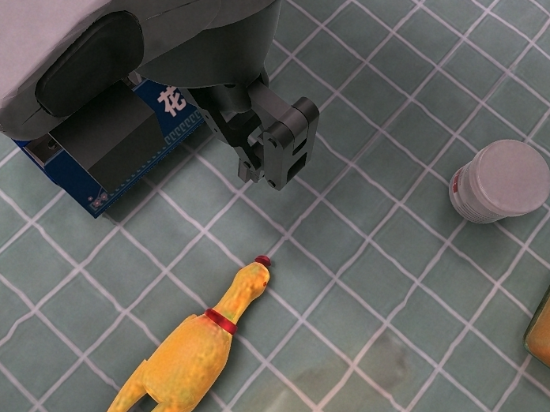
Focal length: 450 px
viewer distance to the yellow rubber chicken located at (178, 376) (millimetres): 272
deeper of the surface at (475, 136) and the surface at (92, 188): surface at (475, 136)
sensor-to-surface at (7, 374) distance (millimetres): 292
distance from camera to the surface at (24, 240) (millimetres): 315
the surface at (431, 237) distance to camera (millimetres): 345
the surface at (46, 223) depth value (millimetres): 319
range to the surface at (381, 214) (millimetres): 345
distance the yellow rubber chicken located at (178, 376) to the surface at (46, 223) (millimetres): 148
